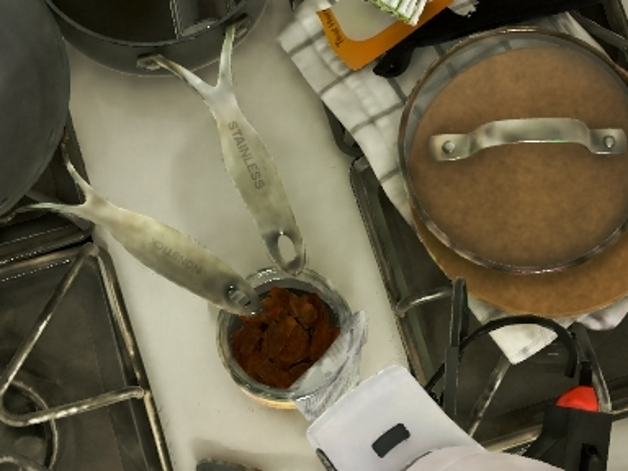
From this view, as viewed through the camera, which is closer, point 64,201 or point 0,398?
point 0,398

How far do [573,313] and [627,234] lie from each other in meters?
0.062

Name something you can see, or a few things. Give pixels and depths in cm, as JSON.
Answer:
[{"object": "glass lid", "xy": [514, 152], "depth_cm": 104.3}, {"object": "stove grate", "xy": [15, 363], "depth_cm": 104.3}, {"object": "dark pot", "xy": [125, 49], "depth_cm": 104.9}]

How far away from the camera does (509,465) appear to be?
2.467ft

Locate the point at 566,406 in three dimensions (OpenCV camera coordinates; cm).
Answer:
(14.1, 9.5, 91.1)

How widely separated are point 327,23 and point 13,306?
0.285 m

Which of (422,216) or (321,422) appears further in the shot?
(422,216)

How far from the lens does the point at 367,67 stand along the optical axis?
1.082 m

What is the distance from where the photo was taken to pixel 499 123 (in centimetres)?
101.7

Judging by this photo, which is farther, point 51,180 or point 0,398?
point 51,180

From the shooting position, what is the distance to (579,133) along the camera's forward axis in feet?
3.345

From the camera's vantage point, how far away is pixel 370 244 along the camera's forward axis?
1101 mm

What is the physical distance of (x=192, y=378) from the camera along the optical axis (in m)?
1.079

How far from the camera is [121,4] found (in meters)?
1.128

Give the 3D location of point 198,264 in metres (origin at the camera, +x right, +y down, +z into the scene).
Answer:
(-0.069, 0.017, 0.978)

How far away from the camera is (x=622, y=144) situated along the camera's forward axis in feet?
3.431

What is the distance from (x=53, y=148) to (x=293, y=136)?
174 mm

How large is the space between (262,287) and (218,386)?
0.073 meters
